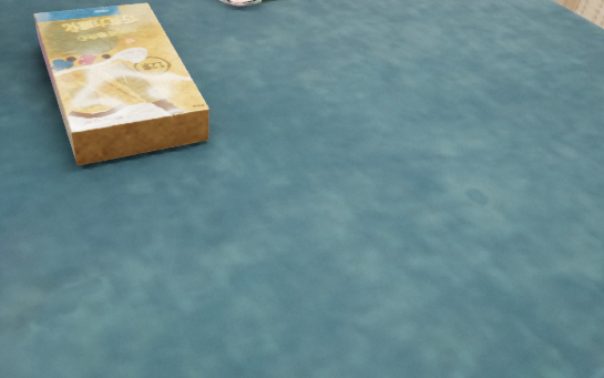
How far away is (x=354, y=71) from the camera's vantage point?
0.502m

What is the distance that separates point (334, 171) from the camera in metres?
0.406

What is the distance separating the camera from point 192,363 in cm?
29.2

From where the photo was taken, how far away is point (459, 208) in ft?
1.288

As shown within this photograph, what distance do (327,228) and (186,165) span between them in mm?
103

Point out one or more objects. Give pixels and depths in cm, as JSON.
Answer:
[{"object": "flat golden-brown box", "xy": [101, 80], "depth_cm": 40.5}]

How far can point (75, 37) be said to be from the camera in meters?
0.440

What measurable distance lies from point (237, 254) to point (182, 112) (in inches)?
4.17

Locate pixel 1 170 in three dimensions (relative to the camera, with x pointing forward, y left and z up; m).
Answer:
(0.373, 0.184, 0.012)

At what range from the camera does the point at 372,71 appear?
19.91 inches

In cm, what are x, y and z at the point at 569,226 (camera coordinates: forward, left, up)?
(39.2, -17.8, -2.5)

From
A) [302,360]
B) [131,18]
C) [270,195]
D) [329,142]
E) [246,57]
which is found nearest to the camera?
[302,360]

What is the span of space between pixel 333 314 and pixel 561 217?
18.2 cm

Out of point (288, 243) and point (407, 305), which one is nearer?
point (407, 305)

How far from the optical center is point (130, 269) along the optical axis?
1.078ft

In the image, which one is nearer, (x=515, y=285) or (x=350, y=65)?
(x=515, y=285)

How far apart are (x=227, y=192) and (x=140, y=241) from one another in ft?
0.210

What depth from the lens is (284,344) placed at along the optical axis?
30.5cm
